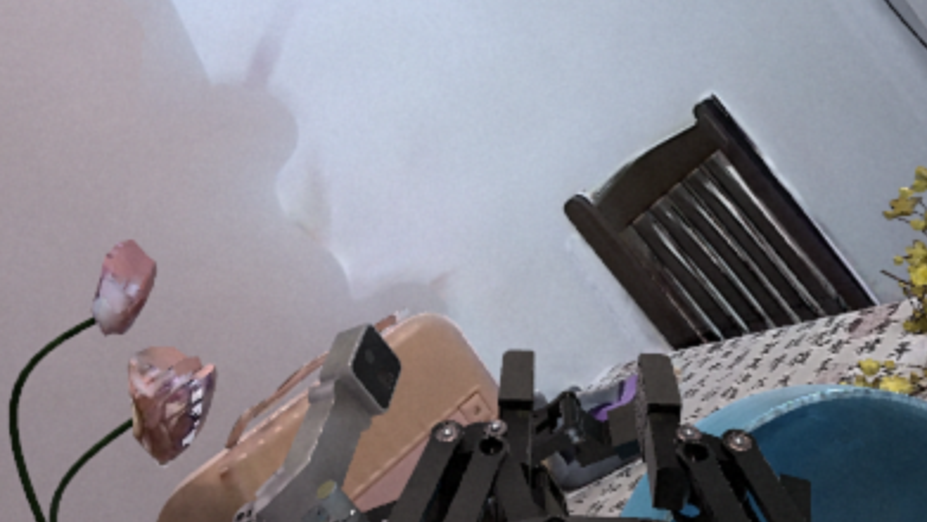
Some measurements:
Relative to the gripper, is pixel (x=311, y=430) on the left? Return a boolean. True
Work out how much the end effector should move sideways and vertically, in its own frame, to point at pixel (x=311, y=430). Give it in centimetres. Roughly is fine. left: 13 and down: 15
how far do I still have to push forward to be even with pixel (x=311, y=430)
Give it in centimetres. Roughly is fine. 14
